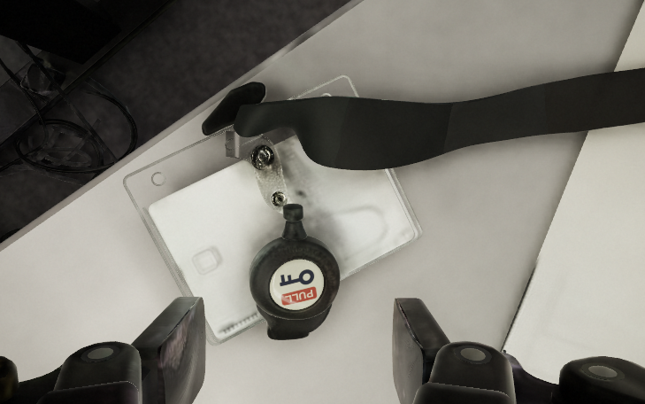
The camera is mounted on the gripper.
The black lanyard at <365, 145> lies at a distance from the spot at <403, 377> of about 0.086 m.
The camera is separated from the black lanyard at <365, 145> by 0.179 m.
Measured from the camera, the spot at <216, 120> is 0.182 m away.
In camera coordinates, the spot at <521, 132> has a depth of 0.191 m.
